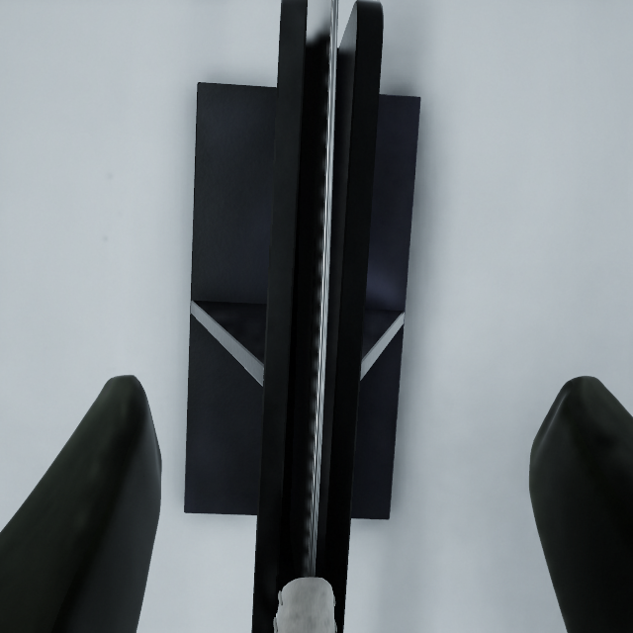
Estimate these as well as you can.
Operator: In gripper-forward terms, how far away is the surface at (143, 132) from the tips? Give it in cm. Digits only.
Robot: 16.7
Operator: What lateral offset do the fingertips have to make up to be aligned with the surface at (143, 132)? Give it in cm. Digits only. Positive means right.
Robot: -6.7
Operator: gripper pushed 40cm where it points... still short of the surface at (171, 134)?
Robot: No.
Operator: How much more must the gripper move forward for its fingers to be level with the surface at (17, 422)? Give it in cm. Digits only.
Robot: 11.0
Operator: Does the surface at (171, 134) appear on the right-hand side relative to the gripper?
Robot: No.
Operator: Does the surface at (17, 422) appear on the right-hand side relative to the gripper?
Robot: No.
